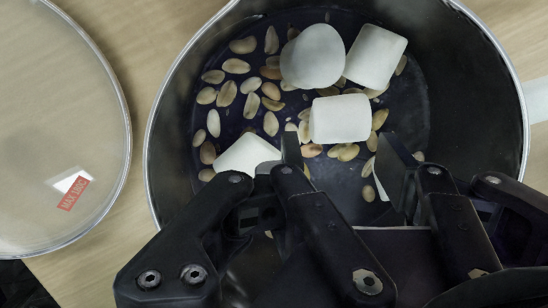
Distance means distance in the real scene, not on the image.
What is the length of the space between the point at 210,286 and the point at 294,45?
134 millimetres

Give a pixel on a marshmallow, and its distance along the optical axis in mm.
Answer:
(346,122), 185 mm

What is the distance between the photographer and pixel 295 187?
4.49 inches

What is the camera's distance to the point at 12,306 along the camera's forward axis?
11.17 inches

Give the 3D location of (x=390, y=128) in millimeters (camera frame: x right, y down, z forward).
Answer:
(74, -16, 222)

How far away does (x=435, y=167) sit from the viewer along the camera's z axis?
0.13 meters

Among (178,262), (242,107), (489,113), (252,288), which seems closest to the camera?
(178,262)

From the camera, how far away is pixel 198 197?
107 mm

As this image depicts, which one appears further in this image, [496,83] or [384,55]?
[384,55]

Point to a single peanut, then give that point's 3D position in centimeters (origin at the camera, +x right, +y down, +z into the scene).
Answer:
(207,93), at (-3.9, -3.6, 20.3)

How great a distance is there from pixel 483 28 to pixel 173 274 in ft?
0.45

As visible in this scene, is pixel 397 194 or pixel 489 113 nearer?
pixel 397 194

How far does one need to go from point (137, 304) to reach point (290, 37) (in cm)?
16.2

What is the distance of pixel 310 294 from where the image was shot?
0.08 metres

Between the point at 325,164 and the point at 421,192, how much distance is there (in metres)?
0.11

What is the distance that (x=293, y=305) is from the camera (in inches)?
2.98

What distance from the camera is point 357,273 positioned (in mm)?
75

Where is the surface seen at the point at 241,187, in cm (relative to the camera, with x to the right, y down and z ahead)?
(-1.1, 1.1, 11.4)

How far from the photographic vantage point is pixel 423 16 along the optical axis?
15.8cm
